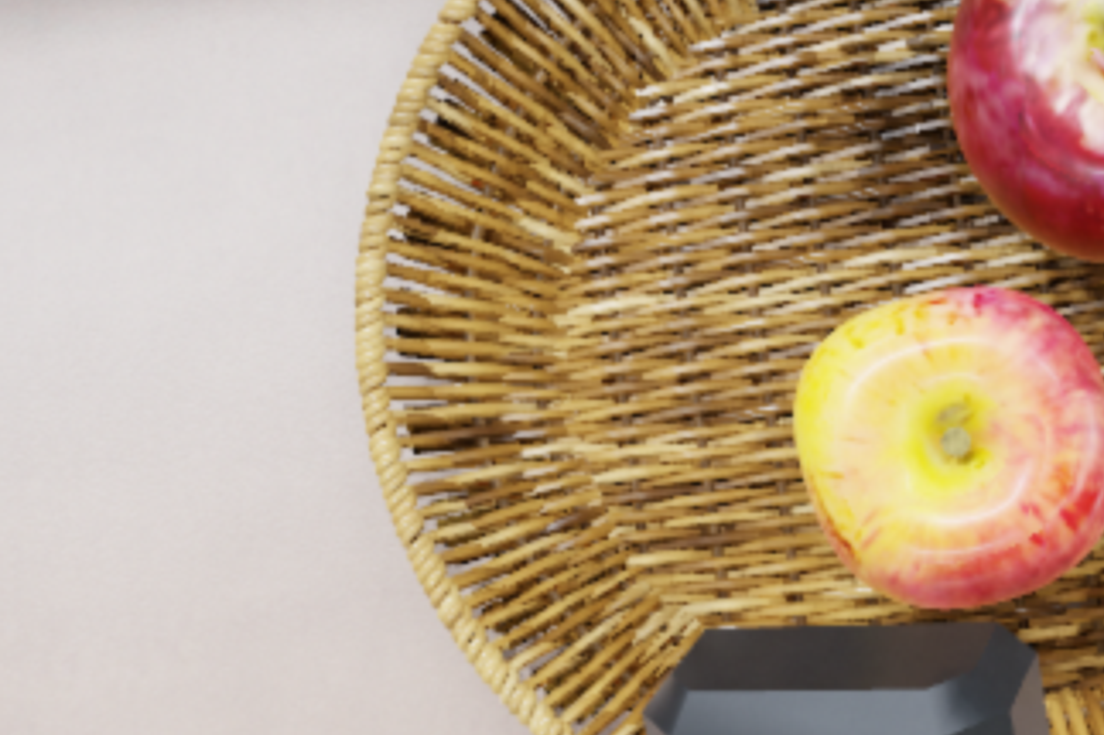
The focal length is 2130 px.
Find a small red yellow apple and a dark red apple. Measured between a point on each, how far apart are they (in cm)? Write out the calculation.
Small red yellow apple: at (989, 487), depth ≈ 42.3 cm
Dark red apple: at (1064, 70), depth ≈ 42.1 cm
Difference in the image plane ≈ 8.4 cm
Depth difference = 42.3 - 42.1 = 0.2 cm
Distance = √(difference in the image plane² + depth difference²) = √(8.4² + 0.2²) = 8.4 cm
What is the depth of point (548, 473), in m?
0.488
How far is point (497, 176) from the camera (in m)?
0.483
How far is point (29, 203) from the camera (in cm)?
51.8
